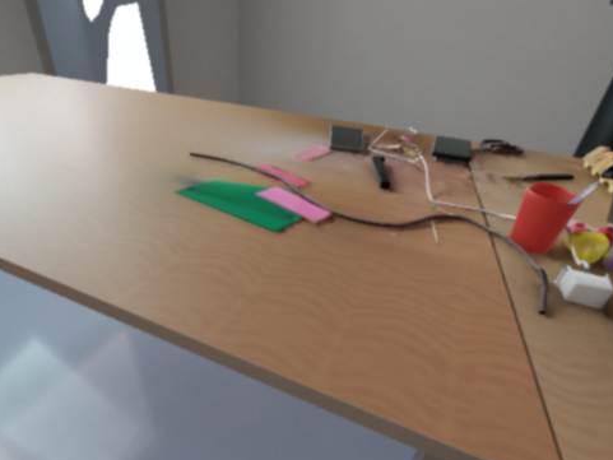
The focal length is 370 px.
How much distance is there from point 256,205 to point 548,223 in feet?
1.175

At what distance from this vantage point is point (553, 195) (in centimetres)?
47.1

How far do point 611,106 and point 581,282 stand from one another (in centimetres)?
86.5

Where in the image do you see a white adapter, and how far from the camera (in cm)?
[572,287], 37.2 cm

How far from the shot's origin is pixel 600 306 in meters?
0.370

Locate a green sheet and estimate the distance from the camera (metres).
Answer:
(223, 193), 0.527 metres

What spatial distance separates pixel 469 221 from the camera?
0.518 metres

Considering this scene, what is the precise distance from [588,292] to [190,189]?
19.31 inches

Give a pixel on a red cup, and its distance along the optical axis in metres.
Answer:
[532,223], 0.447 metres

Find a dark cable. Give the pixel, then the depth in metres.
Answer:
[543, 277], 0.390 metres

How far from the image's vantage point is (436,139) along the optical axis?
2.713 ft

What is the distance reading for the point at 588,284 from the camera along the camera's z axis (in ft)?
1.202

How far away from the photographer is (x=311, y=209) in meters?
0.502

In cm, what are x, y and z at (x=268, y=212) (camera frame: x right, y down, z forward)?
(-5.0, -1.9, 48.8)

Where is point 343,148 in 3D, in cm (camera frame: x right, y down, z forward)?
(7.5, -15.4, 74.8)

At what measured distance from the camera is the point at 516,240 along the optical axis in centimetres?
46.8

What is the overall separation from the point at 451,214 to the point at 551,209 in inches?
4.81

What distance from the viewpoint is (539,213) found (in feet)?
1.434
